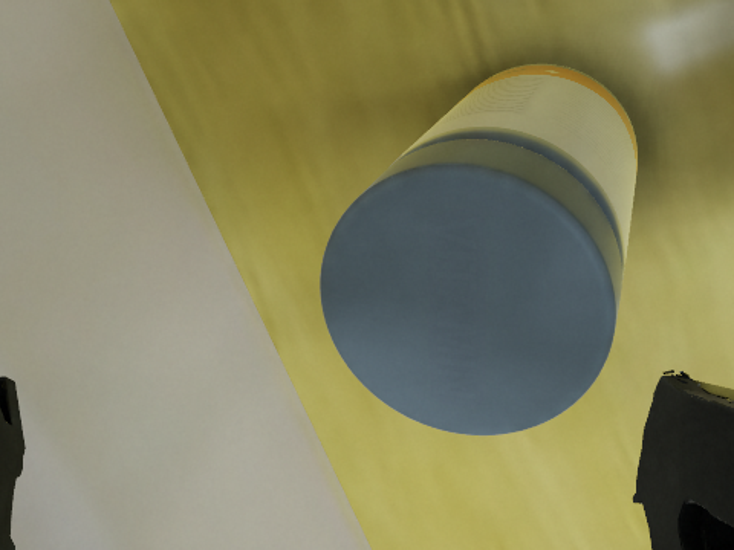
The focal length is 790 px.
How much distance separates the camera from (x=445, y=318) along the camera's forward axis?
13.3 cm

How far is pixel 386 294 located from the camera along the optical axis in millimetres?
135

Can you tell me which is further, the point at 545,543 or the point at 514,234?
the point at 545,543

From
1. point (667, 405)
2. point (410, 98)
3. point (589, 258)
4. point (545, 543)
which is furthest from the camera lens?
point (545, 543)

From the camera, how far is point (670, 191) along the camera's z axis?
8.24 inches

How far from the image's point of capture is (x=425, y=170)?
125 mm

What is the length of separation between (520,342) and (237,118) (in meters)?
0.142

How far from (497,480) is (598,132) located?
140 millimetres

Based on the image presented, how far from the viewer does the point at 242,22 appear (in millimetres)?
229

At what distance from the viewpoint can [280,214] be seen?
25.1 cm

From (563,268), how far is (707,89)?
0.332ft

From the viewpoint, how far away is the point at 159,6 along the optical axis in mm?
236

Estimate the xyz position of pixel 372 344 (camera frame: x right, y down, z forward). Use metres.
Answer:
(0.001, 0.012, 0.140)

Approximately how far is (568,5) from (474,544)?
0.180 m

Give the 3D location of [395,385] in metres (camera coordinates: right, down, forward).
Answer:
(0.005, 0.020, 0.142)

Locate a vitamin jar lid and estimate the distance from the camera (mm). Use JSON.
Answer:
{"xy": [480, 240], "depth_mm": 126}

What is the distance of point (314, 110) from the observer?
0.233m

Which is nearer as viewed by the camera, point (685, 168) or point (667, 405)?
point (667, 405)
